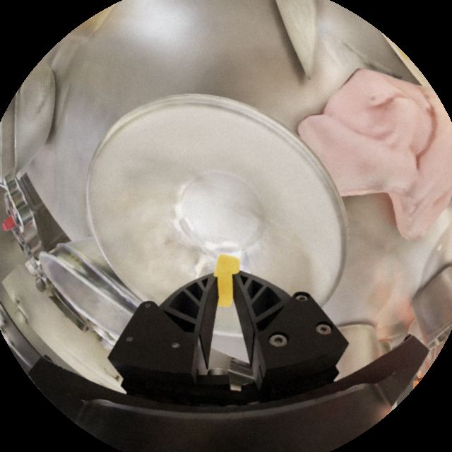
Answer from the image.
gap between jaw tips and the steel bowl at x=96, y=308?
Answer: ~29.6 centimeters
